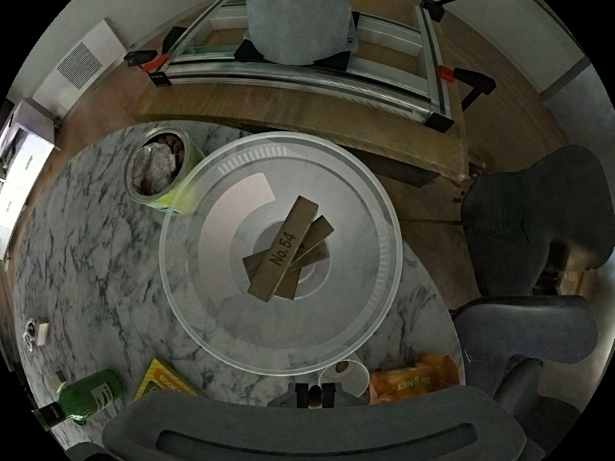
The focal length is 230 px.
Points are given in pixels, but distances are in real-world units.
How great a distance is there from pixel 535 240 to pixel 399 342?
2.609ft

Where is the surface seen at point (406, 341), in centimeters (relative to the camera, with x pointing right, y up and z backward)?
(11.2, -12.5, -21.9)

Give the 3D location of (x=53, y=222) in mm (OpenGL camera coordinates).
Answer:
(-475, 16, -231)

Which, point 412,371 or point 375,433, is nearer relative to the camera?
point 375,433

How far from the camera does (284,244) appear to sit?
5.78 inches

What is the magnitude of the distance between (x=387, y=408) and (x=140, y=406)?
0.13 m

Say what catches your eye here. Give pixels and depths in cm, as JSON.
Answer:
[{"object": "yellow green tin container", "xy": [138, 168], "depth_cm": 19.1}, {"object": "green bottle", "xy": [106, 389], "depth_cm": 16.2}, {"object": "chair", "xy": [507, 230], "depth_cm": 53.6}, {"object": "wooden block", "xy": [285, 240], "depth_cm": 14.7}]

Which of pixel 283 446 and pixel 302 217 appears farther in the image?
pixel 302 217

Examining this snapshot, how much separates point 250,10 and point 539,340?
976 mm

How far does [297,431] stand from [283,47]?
37.5 cm

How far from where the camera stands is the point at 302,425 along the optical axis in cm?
8.2

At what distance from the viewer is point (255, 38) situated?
0.801 ft

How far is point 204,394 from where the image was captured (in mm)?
205

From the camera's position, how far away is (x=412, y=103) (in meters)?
0.26

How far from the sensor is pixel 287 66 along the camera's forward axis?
10.59 inches

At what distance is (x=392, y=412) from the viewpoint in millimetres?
86

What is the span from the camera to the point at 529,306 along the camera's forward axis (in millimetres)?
258

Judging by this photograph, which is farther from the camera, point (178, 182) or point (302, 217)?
point (178, 182)
